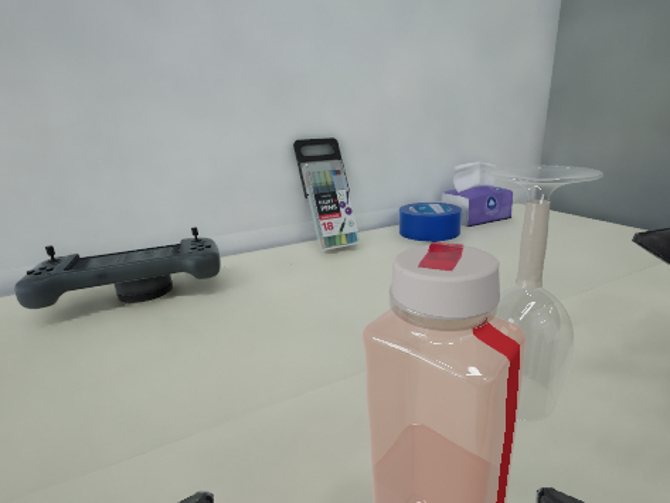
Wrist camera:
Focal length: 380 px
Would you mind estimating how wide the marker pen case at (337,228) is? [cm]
7.8cm
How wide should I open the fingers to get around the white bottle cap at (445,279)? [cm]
3.7cm
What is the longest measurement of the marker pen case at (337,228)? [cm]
19.9cm
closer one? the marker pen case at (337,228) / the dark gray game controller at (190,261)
the dark gray game controller
